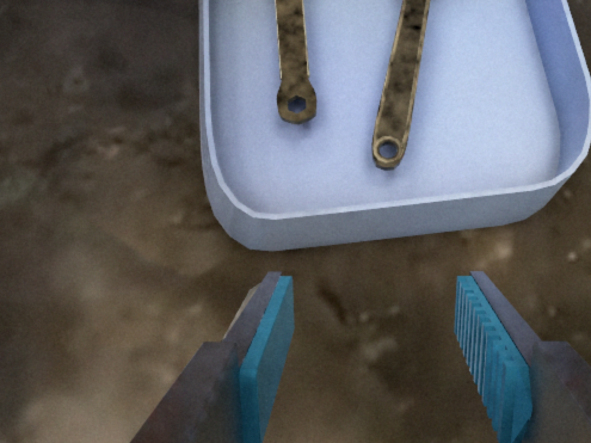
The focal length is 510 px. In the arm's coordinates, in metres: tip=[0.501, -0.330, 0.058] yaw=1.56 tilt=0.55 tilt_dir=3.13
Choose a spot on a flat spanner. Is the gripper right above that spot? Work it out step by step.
Flat spanner: at (290, 68)
Going straight down, the gripper lands at: (368, 335)
Error right in the picture ≈ -0.039 m
Error up in the picture ≈ 0.130 m
Picture right, in the arm's axes = (cos(yaw), sin(yaw)) = (cos(1.56), sin(1.56)) = (0.011, 1.000)
Picture up, in the arm's axes = (-sin(yaw), cos(yaw)) = (-1.000, 0.011)
Move = error right × picture right + error up × picture up = -0.039 × (0.011, 1.000) + 0.130 × (-1.000, 0.011) = (-0.130, -0.038) m
Goal = tip + move = (0.501, -0.330) + (-0.130, -0.038) = (0.371, -0.368) m
Length of the move = √((-0.130)² + (-0.038)²) = 0.135 m
Lined up (within 0.02 m)? 0.135 ≥ 0.02, so no
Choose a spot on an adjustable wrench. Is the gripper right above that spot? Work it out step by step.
Adjustable wrench: at (413, 13)
Going straight down, the gripper lands at: (368, 335)
Error right in the picture ≈ 0.022 m
Error up in the picture ≈ 0.160 m
Picture right, in the arm's axes = (cos(yaw), sin(yaw)) = (cos(1.56), sin(1.56)) = (0.011, 1.000)
Picture up, in the arm's axes = (-sin(yaw), cos(yaw)) = (-1.000, 0.011)
Move = error right × picture right + error up × picture up = 0.022 × (0.011, 1.000) + 0.160 × (-1.000, 0.011) = (-0.160, 0.024) m
Goal = tip + move = (0.501, -0.330) + (-0.160, 0.024) = (0.341, -0.306) m
Length of the move = √((-0.160)² + 0.024²) = 0.162 m
Lined up (within 0.02 m)? 0.162 ≥ 0.02, so no
